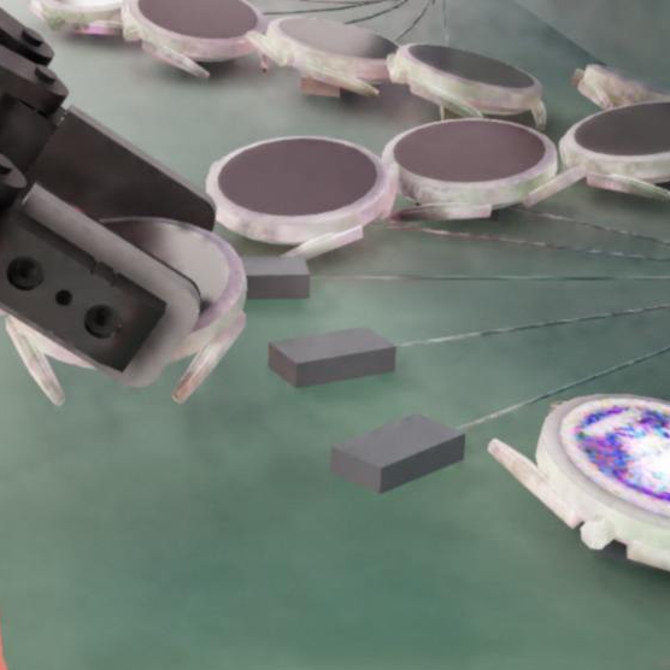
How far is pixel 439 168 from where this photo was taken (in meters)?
0.55

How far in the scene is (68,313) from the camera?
37.1 centimetres

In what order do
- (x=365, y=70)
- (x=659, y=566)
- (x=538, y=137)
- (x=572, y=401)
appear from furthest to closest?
1. (x=365, y=70)
2. (x=538, y=137)
3. (x=572, y=401)
4. (x=659, y=566)

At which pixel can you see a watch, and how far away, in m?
(630, 470), 0.369 m

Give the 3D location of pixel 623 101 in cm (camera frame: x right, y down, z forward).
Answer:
(8.4, -6.8, 61.2)

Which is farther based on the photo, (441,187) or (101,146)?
(441,187)

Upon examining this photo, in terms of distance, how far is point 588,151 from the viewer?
0.57 metres

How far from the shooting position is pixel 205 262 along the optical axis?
41.0cm

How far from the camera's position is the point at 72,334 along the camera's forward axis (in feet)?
1.22

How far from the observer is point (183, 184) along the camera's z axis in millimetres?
426

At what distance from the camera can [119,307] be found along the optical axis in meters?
0.37

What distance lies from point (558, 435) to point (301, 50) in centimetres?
30.2

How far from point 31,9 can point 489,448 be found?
40.5cm

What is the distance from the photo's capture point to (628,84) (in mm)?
610

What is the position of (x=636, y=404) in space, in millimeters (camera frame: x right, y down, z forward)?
(56, 13, 391)

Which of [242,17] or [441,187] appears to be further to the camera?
[242,17]

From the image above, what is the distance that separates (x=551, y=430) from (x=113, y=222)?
0.10m

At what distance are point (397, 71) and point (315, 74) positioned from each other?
33mm
